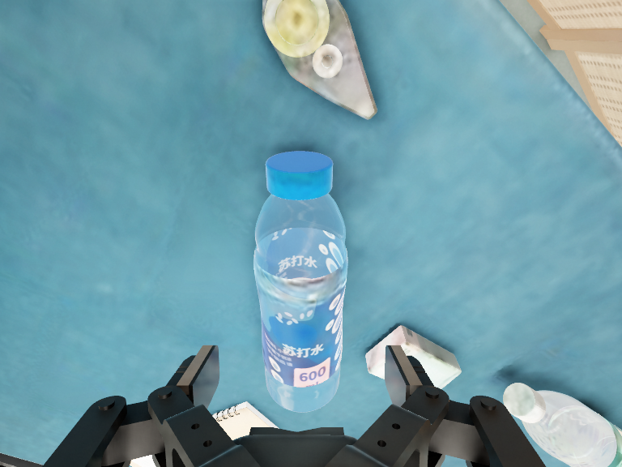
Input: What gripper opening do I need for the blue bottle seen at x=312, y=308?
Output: 0.060 meters or so.
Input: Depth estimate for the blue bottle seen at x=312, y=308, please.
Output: Looks like 0.223 meters.
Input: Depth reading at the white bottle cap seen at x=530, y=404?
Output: Estimated at 0.322 meters.
